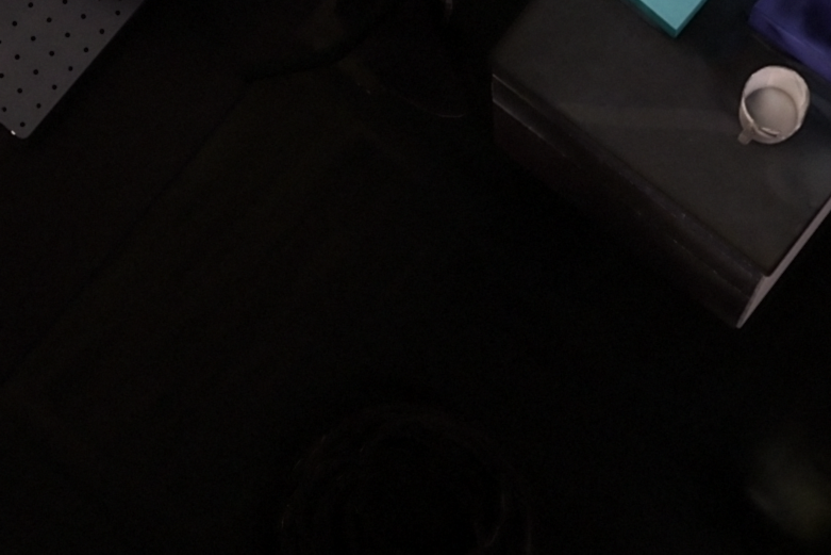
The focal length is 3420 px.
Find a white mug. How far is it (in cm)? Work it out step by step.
Location: (785, 101)
Opposite edges: (740, 104), (808, 107)
Apparent size = √((808 − 740)² + (107 − 104)²) = 68 px
True size ≈ 7.5 cm
Distance = focal length × true size ÷ apparent size = 3420 × 7.5 ÷ 68 = 377.2 cm
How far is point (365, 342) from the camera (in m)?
4.238
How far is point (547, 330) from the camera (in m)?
4.244
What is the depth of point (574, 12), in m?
3.755
